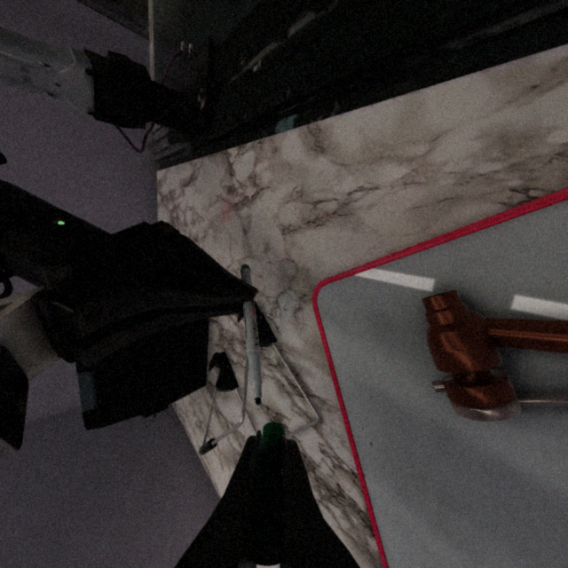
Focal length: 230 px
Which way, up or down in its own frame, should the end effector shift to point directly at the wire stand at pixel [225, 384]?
down

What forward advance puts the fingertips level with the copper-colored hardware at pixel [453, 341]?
4.1cm

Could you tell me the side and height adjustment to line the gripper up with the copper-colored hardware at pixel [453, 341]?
10.2cm right and 4.4cm up

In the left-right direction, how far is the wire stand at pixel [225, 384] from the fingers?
9.5cm left

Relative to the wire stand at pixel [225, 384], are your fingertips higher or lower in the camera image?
lower

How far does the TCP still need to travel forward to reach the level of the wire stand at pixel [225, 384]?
29.1cm

